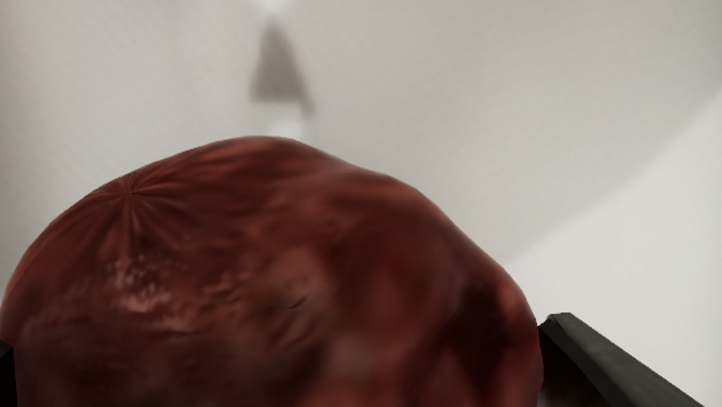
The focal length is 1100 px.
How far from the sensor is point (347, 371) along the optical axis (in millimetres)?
124

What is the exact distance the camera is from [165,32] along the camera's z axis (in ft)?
0.577

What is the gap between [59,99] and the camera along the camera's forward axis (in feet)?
0.586

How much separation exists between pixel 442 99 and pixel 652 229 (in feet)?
0.152

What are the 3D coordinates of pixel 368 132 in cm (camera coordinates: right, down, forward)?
(0.1, -1.2, 18.6)

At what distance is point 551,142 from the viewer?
0.625 feet

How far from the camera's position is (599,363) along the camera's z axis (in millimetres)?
125

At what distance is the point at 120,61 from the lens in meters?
0.177

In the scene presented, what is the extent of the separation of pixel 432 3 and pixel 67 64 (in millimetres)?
60

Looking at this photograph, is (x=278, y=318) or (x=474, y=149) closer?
(x=278, y=318)

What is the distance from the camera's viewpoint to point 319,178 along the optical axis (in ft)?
0.425

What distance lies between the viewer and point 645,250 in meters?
0.201

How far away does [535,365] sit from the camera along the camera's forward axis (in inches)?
5.57

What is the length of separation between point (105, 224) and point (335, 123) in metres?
0.065

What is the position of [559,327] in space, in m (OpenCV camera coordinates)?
(0.025, 0.016, 0.140)

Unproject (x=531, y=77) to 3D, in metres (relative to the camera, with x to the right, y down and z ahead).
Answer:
(0.028, -0.021, 0.185)

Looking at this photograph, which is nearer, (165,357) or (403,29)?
(165,357)

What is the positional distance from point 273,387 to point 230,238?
0.017 metres

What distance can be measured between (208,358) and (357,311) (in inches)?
0.68

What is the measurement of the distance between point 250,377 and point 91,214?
2.7 centimetres
